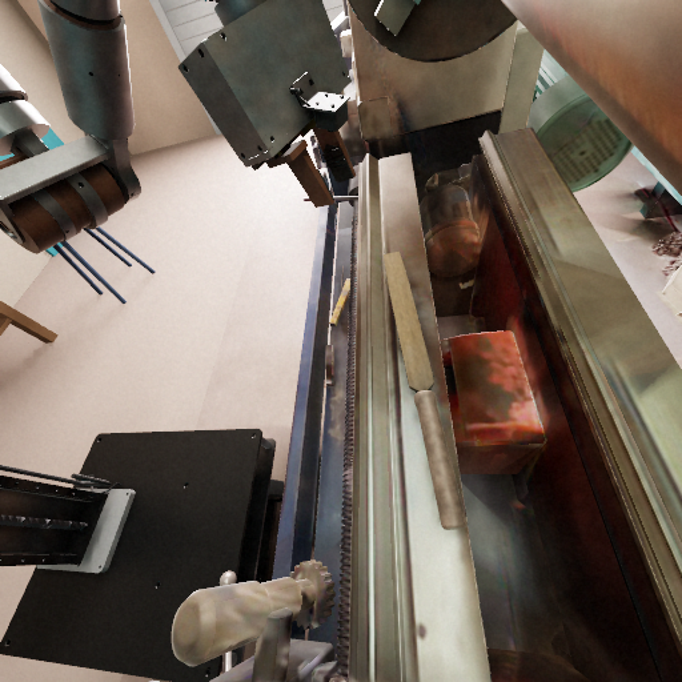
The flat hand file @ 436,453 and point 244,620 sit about 19.1 cm from each other.
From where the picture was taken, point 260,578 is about 95.4 cm away.
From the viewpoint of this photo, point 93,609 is 67.7 cm away.
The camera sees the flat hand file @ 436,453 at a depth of 25.0 cm.
